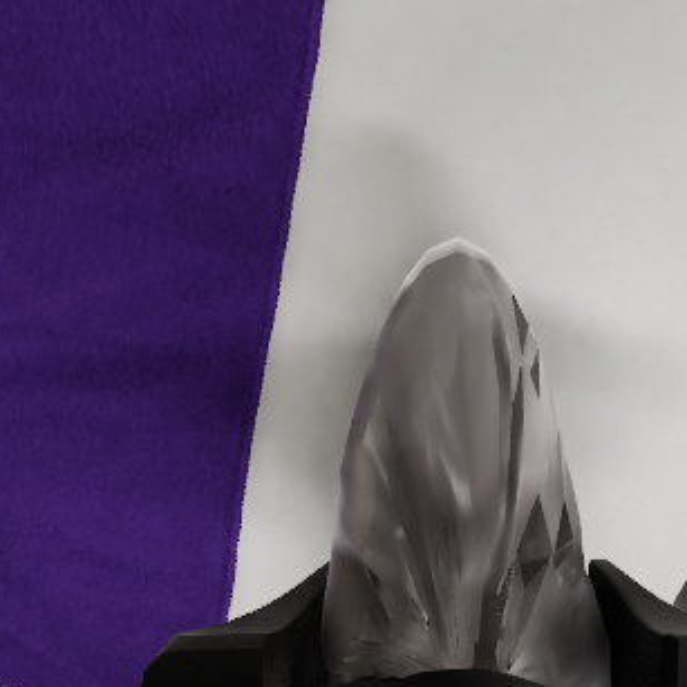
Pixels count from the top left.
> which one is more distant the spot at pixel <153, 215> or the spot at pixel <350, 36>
spot at pixel <153, 215>
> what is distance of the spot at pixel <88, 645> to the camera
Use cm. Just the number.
26.7
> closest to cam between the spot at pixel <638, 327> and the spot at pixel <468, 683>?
spot at pixel <468, 683>
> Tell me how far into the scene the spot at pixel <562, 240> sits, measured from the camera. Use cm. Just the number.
17.8
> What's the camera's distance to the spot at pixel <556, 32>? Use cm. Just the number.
15.8
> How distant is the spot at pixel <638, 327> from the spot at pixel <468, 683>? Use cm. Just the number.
13.4
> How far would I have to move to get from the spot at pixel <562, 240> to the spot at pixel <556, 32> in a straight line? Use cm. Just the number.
5.9
